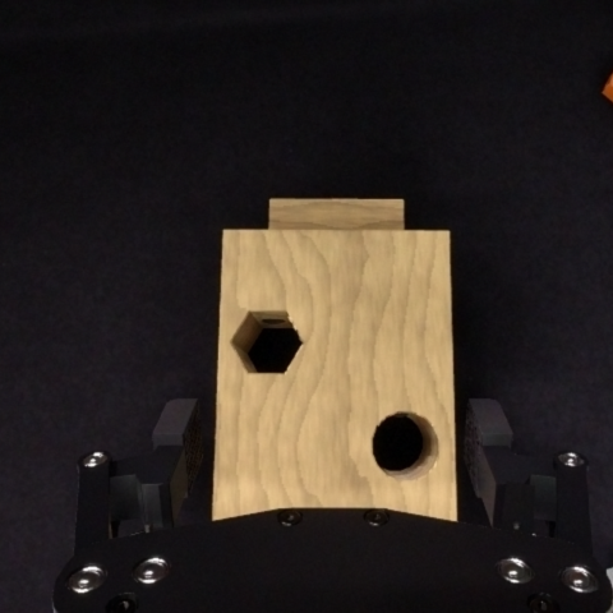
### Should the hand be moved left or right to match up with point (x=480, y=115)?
right

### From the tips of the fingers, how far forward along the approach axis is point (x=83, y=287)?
approximately 3.3 centimeters

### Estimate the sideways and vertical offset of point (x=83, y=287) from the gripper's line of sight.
left 7.5 centimeters, then up 2.9 centimeters

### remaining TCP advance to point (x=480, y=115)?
approximately 6.1 centimeters

